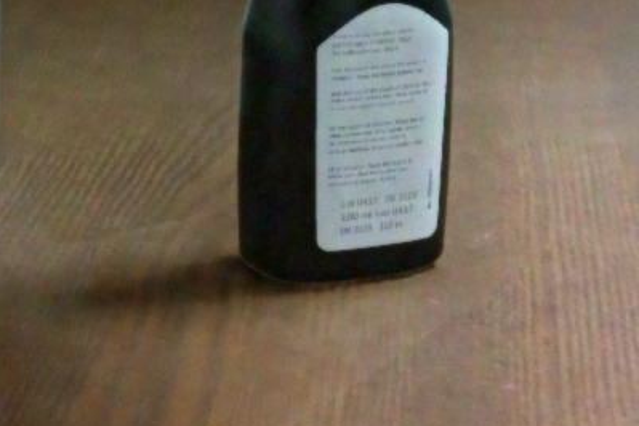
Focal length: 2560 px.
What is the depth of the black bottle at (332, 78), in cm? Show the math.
True size ≈ 5.1 cm
Edges: (240, 76), (453, 81)
Size in pixels = √((453 - 240)² + (81 - 76)²) = 213 px
Distance = focal length × true size / size in pixels = 2560 × 5.1 / 213 = 61.3 cm
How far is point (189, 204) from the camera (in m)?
0.68
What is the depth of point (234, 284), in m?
0.61
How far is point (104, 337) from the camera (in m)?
0.57
